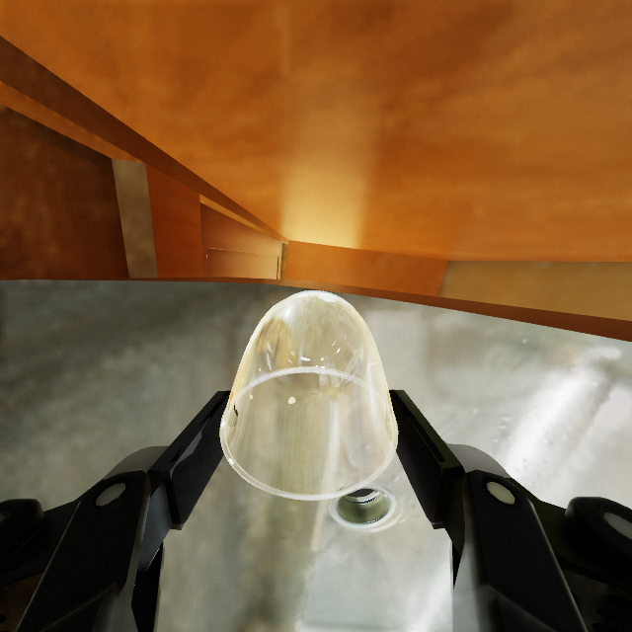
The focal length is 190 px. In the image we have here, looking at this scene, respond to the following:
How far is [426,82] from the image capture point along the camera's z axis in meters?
0.059

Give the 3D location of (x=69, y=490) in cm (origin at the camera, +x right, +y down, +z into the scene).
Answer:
(-8.7, 6.1, 6.7)

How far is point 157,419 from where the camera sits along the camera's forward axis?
10.0 cm

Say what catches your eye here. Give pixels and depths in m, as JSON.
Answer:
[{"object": "drinking glass", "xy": [311, 402], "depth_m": 0.145}]

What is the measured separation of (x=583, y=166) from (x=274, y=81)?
0.465 ft

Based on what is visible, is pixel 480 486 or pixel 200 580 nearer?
pixel 480 486

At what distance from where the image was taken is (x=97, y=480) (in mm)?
76

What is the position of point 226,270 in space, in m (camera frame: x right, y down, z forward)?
(-0.136, -0.070, 0.291)

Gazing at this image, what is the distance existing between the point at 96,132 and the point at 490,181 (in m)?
0.208

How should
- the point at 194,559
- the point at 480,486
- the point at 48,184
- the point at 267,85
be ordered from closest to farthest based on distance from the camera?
the point at 480,486, the point at 267,85, the point at 48,184, the point at 194,559

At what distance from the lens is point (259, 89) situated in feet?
0.229

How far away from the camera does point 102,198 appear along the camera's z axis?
0.114 meters

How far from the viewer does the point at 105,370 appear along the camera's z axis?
0.065m

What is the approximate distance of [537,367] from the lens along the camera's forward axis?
0.716 feet

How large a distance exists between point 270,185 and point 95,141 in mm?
103

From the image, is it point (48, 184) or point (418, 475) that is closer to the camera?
point (418, 475)

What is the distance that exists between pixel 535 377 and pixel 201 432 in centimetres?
33.5

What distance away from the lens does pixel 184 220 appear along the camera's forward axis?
0.155 meters
